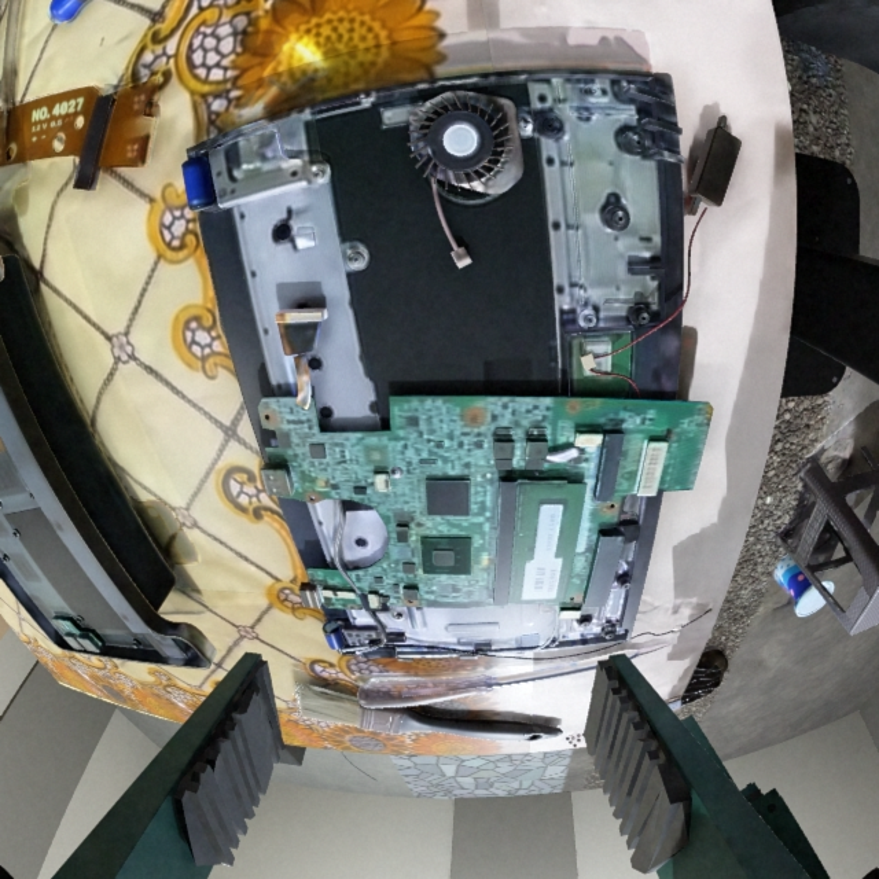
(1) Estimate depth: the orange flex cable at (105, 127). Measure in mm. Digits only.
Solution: 125
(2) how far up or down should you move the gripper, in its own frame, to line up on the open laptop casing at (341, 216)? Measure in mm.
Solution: up: 131
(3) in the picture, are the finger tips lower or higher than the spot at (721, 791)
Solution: higher
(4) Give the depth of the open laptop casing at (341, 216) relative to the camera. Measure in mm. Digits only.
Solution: 139
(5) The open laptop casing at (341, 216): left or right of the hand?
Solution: left
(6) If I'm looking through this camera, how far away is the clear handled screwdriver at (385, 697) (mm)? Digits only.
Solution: 261
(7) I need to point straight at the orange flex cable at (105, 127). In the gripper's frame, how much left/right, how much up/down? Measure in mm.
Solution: left: 142, then up: 191
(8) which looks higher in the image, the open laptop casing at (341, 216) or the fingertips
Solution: the open laptop casing at (341, 216)
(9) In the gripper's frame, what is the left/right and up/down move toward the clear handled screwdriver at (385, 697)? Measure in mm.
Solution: left: 34, then down: 121
